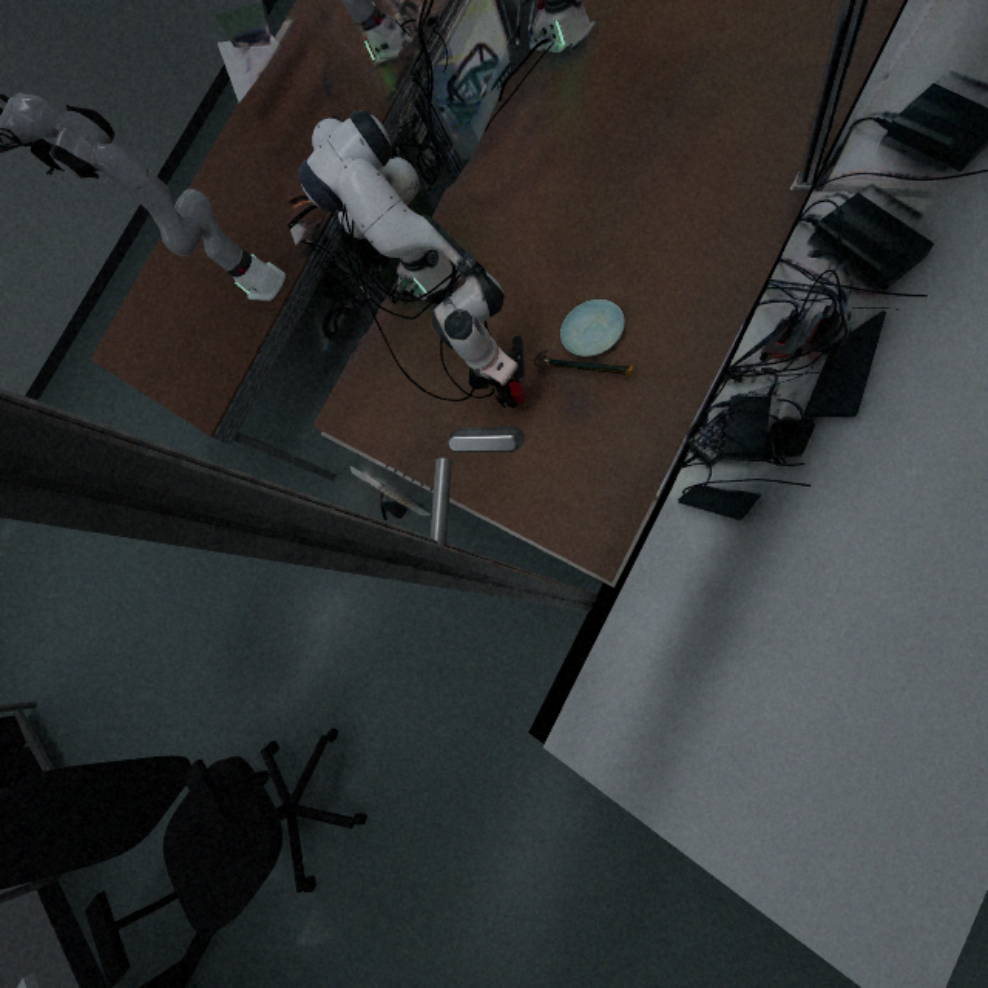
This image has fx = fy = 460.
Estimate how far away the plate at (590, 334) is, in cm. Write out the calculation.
True span ≈ 18.0 cm
Opposite edges: (569, 350), (615, 304)
Span in the image = √((615 − 569)² + (350 − 304)²) = 65 px
Distance = focal length × true span ÷ span in the image = 460 × 18.0 ÷ 65 = 127.4 cm
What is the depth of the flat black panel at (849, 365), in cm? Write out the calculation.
True span ≈ 25.1 cm
Opposite edges: (828, 416), (869, 319)
Span in the image = √((869 − 828)² + (416 − 319)²) = 105 px
Distance = focal length × true span ÷ span in the image = 460 × 25.1 ÷ 105 = 110.0 cm
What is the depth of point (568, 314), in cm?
136.3
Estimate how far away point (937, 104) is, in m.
1.104
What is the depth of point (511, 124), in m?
1.699
